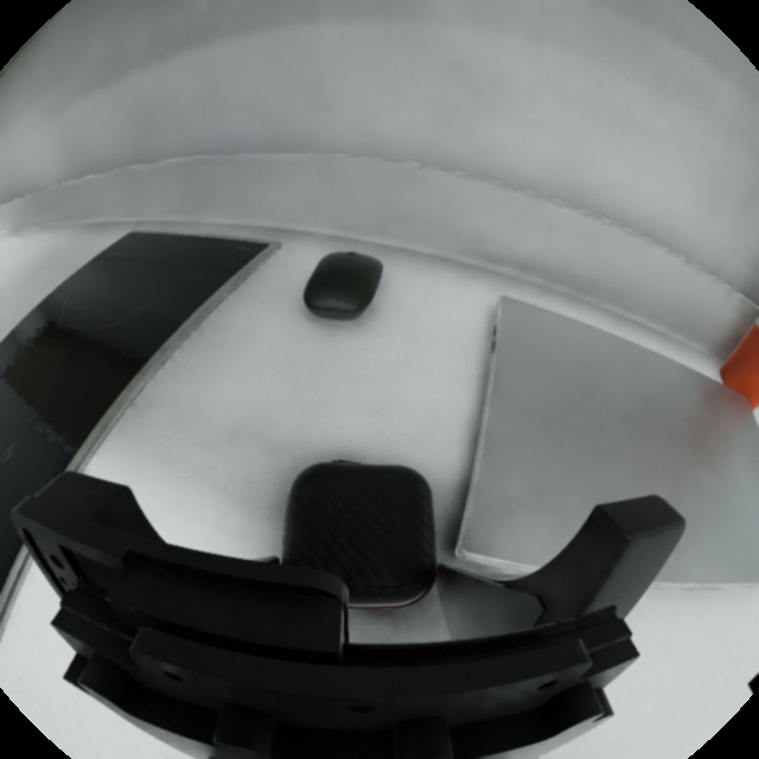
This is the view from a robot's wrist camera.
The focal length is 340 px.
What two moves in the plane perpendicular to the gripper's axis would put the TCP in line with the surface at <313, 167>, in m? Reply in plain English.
It's 0.059 m left and 0.261 m up.
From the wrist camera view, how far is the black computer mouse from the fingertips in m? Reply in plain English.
I'd put it at 0.199 m.
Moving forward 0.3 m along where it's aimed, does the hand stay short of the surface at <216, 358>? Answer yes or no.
No.
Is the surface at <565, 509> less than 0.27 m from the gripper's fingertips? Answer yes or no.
Yes.
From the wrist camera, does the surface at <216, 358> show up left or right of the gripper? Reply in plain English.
Hmm, left.
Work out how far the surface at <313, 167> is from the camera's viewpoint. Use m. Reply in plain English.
The surface at <313, 167> sits about 0.335 m away.
